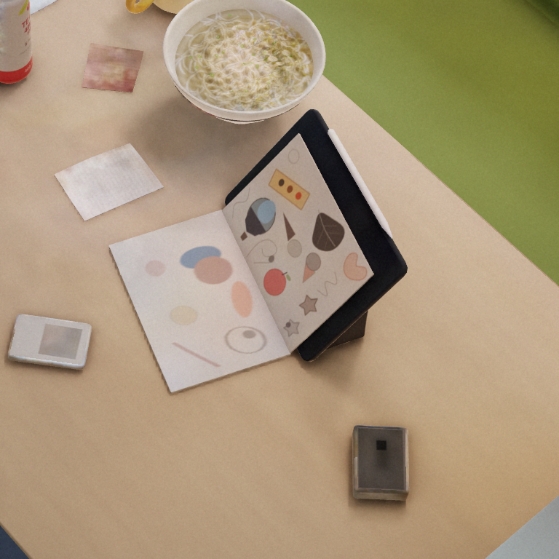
Question: Is the gap between the camera and the white bowl @ x=267, y=57 smaller than 4 meters?
Answer: yes

Question: Distance of the black rectangular slab @ x=367, y=228 from the lens?
Answer: 2.09 meters

Question: Need depth of the small dark grey box @ x=385, y=480 from the camera.
Answer: 2.04 meters

Question: Q: distance between the white stylus @ x=361, y=183 and the point at x=128, y=176?
Answer: 0.33 meters

Question: In the actual world, the white paper slip @ x=119, y=183 is how far from the white bowl @ x=267, y=57?
Answer: 0.24 meters

Question: ok so the pinkish square card @ x=100, y=74 and the point at x=486, y=15, which one is further away from the camera in this shot
Answer: the point at x=486, y=15

